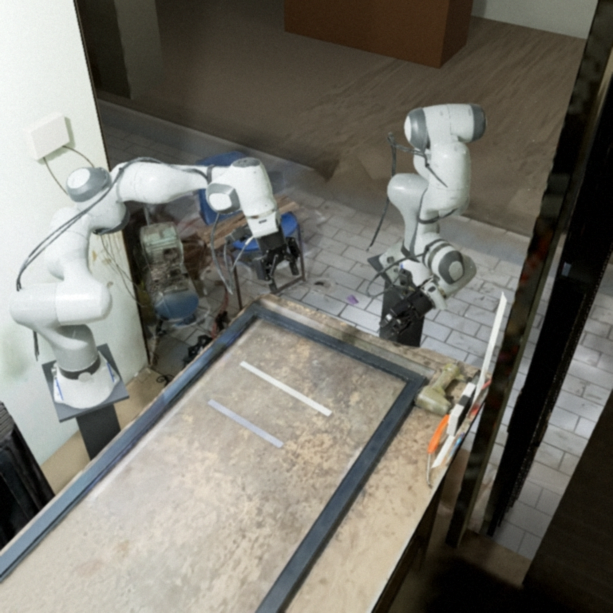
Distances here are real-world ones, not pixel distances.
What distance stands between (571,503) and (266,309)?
110.0 centimetres

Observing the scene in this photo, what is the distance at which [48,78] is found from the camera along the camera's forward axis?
2.128 meters

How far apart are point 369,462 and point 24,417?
4.725 ft

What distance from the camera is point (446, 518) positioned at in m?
2.615

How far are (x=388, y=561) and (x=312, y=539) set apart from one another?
186mm

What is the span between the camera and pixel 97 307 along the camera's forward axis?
1743 millimetres

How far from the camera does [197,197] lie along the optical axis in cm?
336.6

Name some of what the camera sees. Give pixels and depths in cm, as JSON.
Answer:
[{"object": "white wall box", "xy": [52, 136], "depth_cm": 217.2}, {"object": "rectangular tabletop", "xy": [185, 528], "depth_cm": 168.3}, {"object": "blue chair", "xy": [290, 225], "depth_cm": 340.4}, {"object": "machine", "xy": [164, 249], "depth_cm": 313.5}]

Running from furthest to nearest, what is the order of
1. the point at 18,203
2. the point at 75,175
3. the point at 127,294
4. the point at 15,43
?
1. the point at 127,294
2. the point at 18,203
3. the point at 15,43
4. the point at 75,175

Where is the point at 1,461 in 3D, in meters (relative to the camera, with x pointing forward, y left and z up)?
(2.093, 0.919, -0.469)

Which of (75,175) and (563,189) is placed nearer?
(563,189)

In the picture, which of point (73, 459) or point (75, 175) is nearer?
point (75, 175)

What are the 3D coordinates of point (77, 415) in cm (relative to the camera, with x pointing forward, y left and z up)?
(194.4, 64.1, -30.6)

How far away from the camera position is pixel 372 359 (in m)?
2.097

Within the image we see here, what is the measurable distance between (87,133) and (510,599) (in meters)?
2.154

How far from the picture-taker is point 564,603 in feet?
7.743

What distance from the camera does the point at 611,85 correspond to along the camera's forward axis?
4.560ft

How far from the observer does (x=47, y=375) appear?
204.3 centimetres
